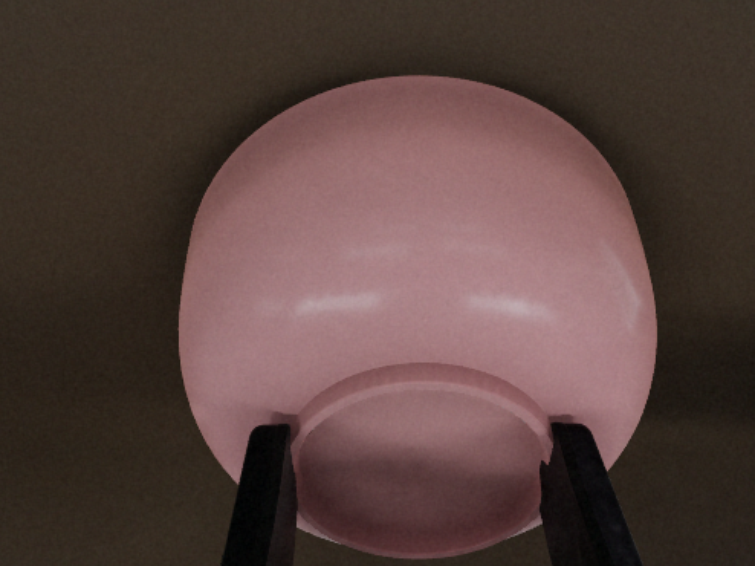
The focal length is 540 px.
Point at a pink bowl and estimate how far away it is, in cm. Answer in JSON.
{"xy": [468, 242], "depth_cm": 8.8}
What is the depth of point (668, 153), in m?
0.145
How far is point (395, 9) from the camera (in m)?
0.125
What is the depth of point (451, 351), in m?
0.089
